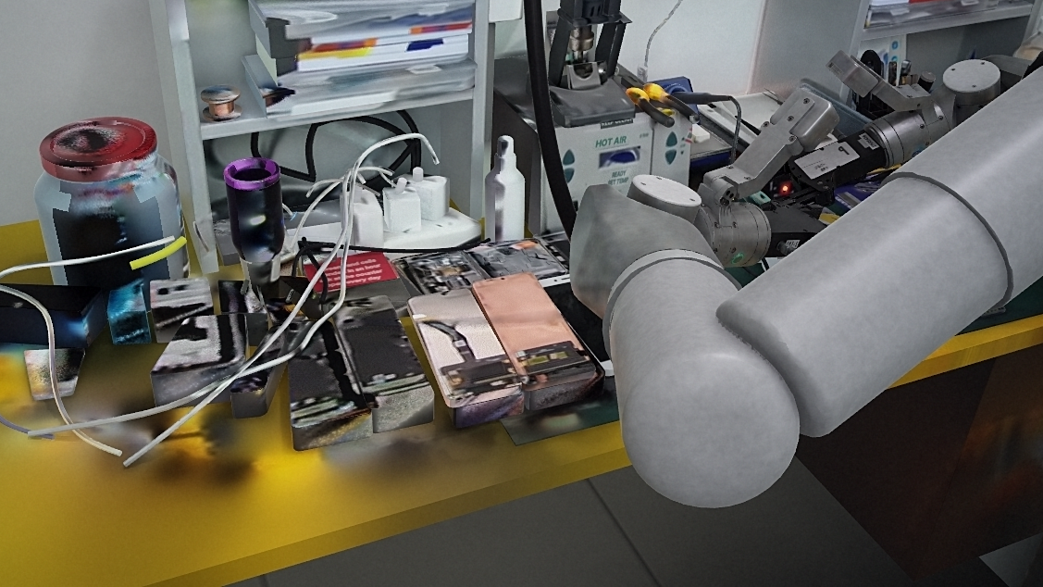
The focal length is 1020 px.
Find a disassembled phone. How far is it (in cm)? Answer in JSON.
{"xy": [376, 358], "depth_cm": 94.7}
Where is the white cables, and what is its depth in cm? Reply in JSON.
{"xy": [358, 161], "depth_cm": 105.1}
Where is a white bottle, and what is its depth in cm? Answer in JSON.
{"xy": [497, 198], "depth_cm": 112.6}
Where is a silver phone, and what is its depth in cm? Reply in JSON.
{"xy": [486, 366], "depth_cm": 93.1}
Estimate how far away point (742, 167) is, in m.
0.868
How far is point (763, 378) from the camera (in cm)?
48.9
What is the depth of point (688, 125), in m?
1.175
